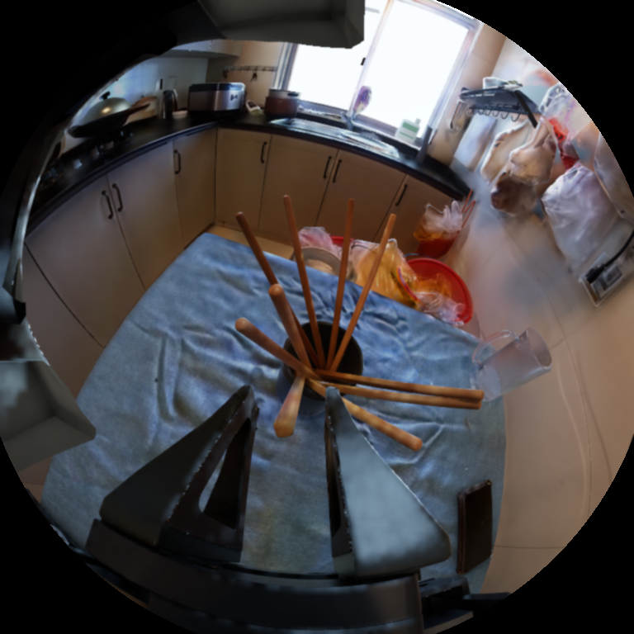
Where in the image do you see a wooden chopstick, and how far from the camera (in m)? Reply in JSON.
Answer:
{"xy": [289, 405], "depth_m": 0.096}

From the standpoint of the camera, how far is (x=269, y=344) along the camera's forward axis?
10.6 centimetres

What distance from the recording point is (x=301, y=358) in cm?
16.9

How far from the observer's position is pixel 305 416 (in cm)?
27.2

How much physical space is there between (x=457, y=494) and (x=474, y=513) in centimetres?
5.1

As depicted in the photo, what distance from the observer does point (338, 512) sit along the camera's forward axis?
2.57 inches

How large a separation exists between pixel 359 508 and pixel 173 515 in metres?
0.04

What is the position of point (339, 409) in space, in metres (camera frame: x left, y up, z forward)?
(-0.008, -0.032, 0.078)

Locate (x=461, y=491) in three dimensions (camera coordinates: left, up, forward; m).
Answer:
(-0.224, -0.270, 0.239)

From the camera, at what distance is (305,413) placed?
10.16 inches

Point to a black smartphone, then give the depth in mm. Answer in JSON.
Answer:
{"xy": [473, 522], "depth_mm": 201}

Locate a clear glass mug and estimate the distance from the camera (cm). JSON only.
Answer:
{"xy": [506, 374], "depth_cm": 29.2}

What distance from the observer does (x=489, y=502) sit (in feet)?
0.73

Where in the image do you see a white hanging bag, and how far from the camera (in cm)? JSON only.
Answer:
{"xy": [566, 241], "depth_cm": 29.5}

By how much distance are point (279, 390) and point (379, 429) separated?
178mm

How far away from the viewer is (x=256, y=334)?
9.2 cm

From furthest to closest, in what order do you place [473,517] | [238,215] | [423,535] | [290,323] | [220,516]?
1. [473,517]
2. [238,215]
3. [290,323]
4. [220,516]
5. [423,535]

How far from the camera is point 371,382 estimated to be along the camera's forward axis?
17.5cm

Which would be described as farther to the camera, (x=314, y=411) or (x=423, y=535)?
(x=314, y=411)

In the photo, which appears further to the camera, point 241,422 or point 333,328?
point 333,328
